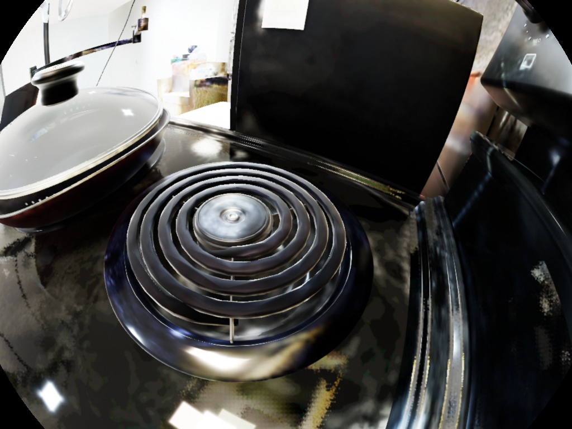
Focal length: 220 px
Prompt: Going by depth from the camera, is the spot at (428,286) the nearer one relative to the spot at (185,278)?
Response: no

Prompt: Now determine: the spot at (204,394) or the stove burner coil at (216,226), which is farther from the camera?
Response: the stove burner coil at (216,226)

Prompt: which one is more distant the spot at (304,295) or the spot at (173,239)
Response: the spot at (173,239)

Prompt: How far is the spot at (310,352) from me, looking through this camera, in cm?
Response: 9.2cm

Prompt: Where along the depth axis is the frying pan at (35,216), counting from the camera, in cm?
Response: 7.2cm

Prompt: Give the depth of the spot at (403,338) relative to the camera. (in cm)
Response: 10.3cm

